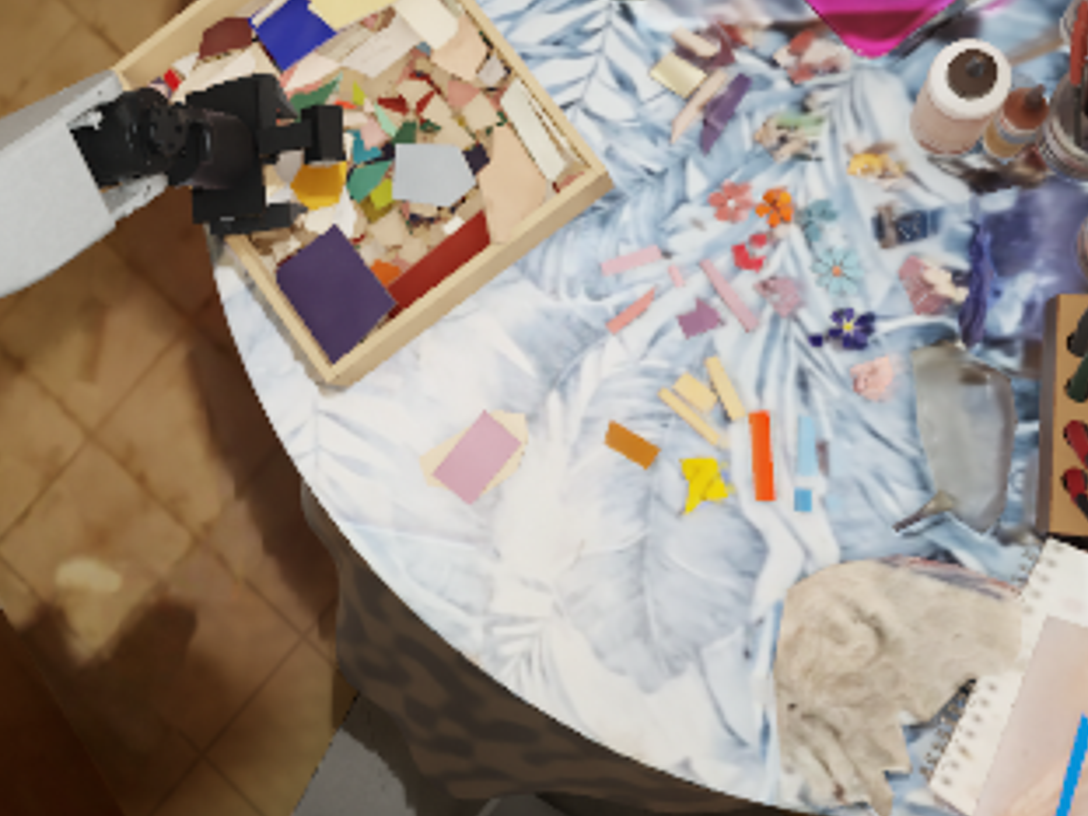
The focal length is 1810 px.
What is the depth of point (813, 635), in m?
1.413
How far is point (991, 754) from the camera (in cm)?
136.7
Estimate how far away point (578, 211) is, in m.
1.527
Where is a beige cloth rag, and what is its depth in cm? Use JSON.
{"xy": [841, 625], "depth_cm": 140.8}
